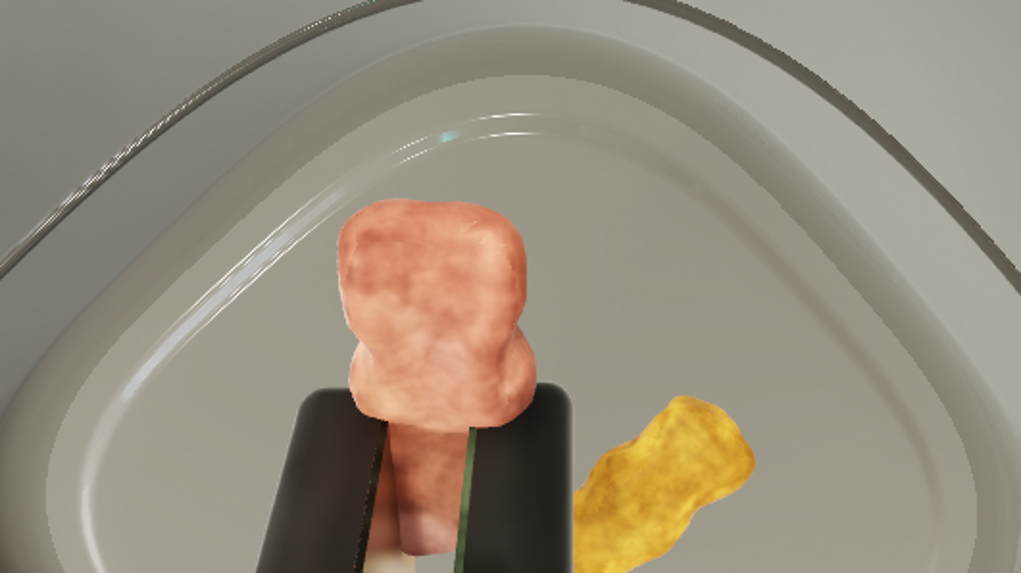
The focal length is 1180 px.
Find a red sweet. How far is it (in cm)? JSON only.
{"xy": [439, 318], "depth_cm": 7.3}
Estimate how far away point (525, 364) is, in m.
0.08
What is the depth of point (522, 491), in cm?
7.3
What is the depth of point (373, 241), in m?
0.07
